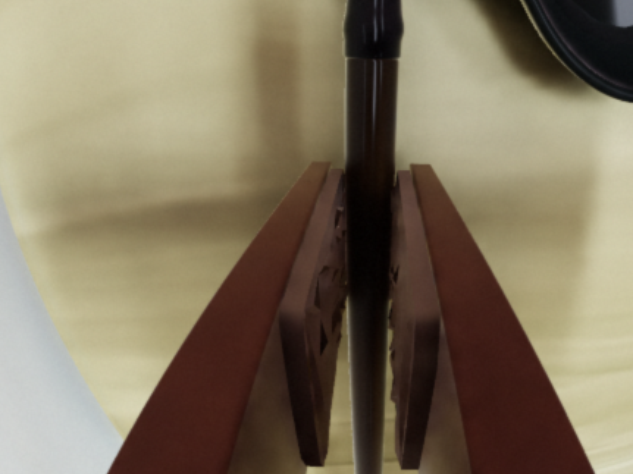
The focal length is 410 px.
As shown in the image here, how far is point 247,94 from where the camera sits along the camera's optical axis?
0.089 metres

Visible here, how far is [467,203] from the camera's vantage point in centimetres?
9.1

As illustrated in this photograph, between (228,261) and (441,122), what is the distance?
0.063 m

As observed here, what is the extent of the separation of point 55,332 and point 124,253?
5.9 cm

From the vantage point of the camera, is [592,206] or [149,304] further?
[149,304]

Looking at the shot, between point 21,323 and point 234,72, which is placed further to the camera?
point 21,323

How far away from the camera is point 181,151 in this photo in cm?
9.6

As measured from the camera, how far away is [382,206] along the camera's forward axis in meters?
0.060

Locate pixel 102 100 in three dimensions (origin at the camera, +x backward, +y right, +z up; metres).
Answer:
(-0.094, -0.057, 0.035)

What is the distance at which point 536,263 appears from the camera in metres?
0.094

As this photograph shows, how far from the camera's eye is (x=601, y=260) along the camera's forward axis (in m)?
0.091

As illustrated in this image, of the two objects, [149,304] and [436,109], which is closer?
[436,109]

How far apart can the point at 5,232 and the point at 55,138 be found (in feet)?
0.148

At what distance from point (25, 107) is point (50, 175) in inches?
0.86

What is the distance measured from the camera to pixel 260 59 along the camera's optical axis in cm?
8.5

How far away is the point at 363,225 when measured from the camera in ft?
0.202

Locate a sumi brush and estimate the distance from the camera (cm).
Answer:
(376,28), 4.8 cm

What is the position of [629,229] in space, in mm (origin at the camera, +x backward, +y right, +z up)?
(-86, 82, 3)
